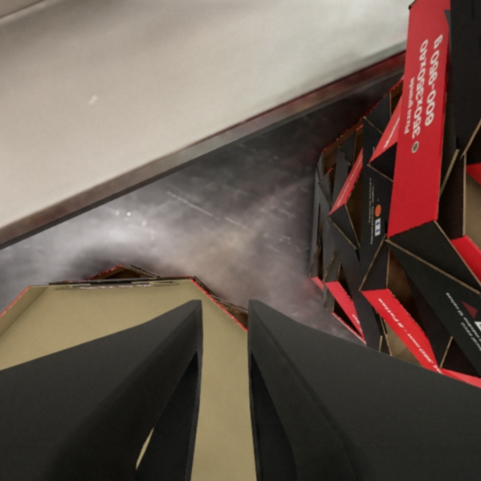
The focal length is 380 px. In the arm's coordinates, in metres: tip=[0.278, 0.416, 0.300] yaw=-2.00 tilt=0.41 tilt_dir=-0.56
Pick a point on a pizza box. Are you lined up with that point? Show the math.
Pizza box: pixel (422, 120)
Where the gripper would land: (213, 275)
Error right in the image ~ 0.104 m
Error up in the image ~ 0.088 m
Image right, in the arm's axes = (cos(yaw), sin(yaw)) = (cos(-2.00), sin(-2.00)) = (-0.416, -0.909)
Image up, in the arm's axes = (-sin(yaw), cos(yaw)) = (0.909, -0.416)
Move = error right * image right + error up * image up = 0.104 * (-0.416, -0.909) + 0.088 * (0.909, -0.416) = (0.037, -0.131) m
Target = tip + move = (0.278, 0.416) + (0.037, -0.131) = (0.315, 0.285) m
Distance to move = sqrt(0.037**2 + (-0.131)**2) = 0.136 m
Lined up (within 0.02 m)? 0.136 >= 0.02, so no
